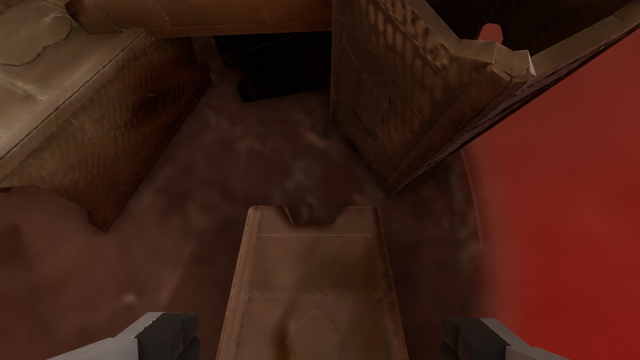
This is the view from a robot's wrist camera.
Question: What's the left-right and up-down distance between where the gripper is pointing and the point at <52, 69> in mm?
Answer: left by 122 / up by 100

Question: What's the left-right and up-down distance between where the gripper is pointing and the point at <0, 135> in mm?
Answer: left by 130 / up by 68

Question: What's the left-right and up-down distance between where the gripper is pointing and the point at <249, 241> in mm?
Answer: left by 30 / up by 23

Question: How much reach is still needed along the approach axis to get level with the point at <0, 135> in mm? Leave out the unit.
Answer: 27

